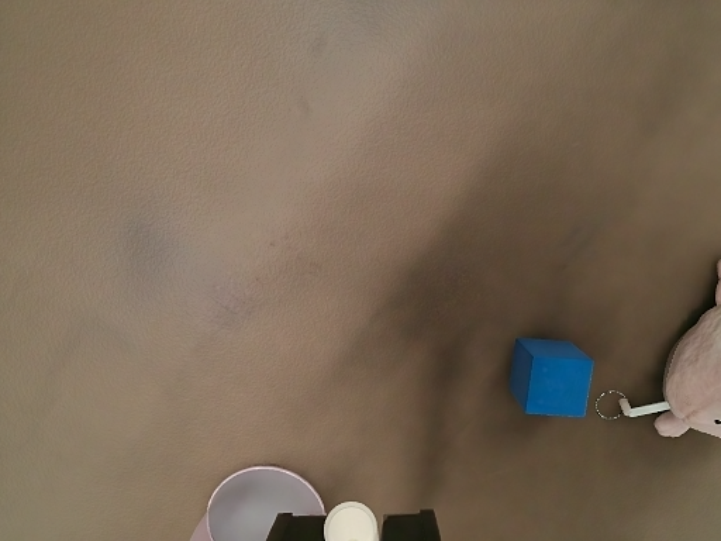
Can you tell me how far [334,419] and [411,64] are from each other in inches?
8.75

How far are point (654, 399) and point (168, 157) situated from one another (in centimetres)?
33.7

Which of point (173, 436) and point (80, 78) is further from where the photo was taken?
point (173, 436)

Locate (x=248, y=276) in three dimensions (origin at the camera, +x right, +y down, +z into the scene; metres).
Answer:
(-0.069, 0.004, 0.320)

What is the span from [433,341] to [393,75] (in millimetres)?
161

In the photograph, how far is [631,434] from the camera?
0.339m

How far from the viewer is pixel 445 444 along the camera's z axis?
340 mm

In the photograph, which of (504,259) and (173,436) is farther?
(173,436)

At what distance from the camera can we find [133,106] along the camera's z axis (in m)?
0.302

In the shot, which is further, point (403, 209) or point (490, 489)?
point (490, 489)

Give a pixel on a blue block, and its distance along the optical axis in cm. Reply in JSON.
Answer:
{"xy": [547, 382], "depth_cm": 29.5}

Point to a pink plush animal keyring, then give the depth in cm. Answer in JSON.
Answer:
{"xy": [699, 355], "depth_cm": 29.1}

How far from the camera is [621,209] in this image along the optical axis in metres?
0.312

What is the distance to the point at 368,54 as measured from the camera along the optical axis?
0.972 ft

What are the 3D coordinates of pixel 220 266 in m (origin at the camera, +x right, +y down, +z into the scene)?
(-0.086, -0.002, 0.319)

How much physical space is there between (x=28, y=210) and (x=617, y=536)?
432 millimetres

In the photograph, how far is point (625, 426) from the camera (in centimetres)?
33.8

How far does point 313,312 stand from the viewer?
1.063 feet

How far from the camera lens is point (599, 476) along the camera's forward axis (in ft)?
1.129
